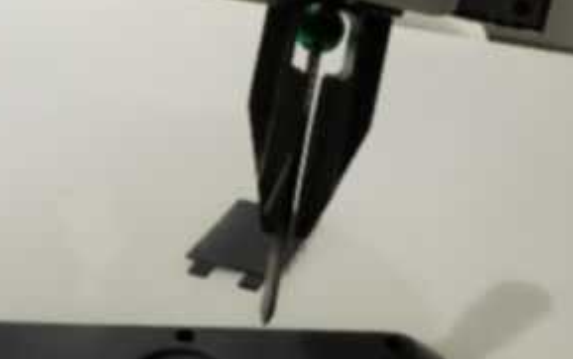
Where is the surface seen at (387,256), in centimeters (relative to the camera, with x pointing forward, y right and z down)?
(34.9, 4.8, 3.7)

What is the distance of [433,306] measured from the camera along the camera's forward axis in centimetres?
31.6

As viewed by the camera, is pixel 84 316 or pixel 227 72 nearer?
pixel 84 316

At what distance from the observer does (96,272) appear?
12.82 inches

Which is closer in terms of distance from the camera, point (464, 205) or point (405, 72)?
point (464, 205)

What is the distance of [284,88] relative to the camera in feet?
0.694

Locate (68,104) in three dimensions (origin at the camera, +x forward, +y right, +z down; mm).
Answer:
(504, -150, -52)

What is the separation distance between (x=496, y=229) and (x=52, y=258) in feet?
0.719

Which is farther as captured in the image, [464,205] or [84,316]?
[464,205]

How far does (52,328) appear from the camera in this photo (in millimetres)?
256

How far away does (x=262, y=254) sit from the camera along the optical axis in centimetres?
34.0

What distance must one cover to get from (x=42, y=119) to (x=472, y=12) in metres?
0.343

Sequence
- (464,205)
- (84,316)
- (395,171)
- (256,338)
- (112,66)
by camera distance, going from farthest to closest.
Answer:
(112,66) > (395,171) > (464,205) > (84,316) > (256,338)

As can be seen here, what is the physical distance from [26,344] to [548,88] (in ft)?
1.550

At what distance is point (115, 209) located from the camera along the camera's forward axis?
37.7cm

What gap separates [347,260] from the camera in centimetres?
34.5

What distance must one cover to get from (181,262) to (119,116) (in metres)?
0.185

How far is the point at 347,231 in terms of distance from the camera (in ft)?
1.211

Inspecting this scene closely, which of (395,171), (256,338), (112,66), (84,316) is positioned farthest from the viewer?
(112,66)

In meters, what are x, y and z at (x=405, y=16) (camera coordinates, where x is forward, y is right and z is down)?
(0.756, 0.124, -0.170)

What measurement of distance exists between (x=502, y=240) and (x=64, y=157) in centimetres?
24.9

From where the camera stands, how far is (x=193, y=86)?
1.805 feet

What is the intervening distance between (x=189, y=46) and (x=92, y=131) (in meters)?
0.202
